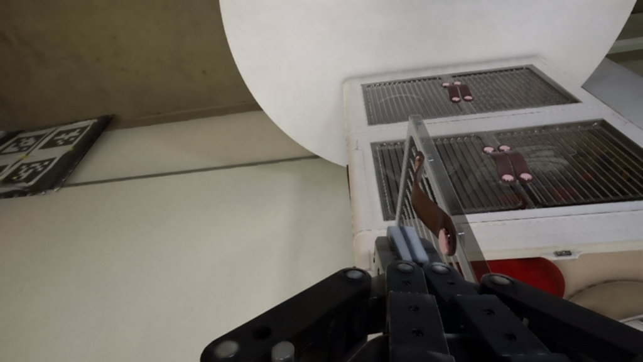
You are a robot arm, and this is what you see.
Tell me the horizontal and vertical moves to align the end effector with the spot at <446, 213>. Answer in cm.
Correction is 3.6 cm to the right and 0.2 cm up.
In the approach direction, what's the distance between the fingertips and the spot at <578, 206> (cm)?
About 27.3 cm.
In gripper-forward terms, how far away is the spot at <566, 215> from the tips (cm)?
That'd be 26.2 cm.
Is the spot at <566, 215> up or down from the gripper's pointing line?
In the gripper frame, the vertical direction toward the spot at <566, 215> is down.
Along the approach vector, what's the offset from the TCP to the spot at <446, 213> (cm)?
I'd say 4.1 cm.
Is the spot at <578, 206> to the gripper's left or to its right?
It's right for the spot at <578, 206>.
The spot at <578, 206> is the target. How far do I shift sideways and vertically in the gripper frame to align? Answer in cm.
To center the spot at <578, 206> on the tool axis, the gripper moves 28.2 cm to the right and 7.1 cm down.
